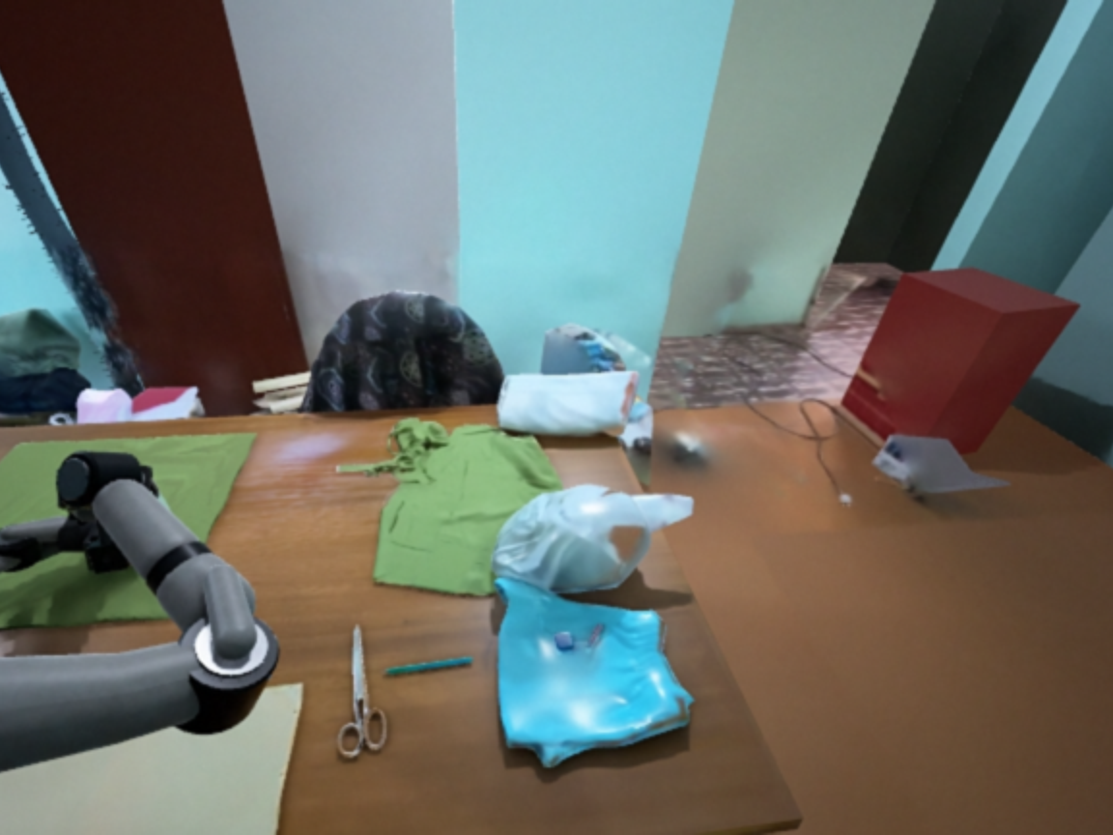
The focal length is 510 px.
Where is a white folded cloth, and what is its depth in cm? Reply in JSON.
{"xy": [540, 414], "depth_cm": 114.7}
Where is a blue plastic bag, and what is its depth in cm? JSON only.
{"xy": [605, 683], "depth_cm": 70.7}
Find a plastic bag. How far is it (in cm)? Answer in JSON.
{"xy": [599, 547], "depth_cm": 77.1}
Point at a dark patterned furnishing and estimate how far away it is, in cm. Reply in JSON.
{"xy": [402, 339], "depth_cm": 120.6}
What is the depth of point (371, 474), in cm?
105.5
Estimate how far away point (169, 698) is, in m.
0.418
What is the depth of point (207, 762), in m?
0.623
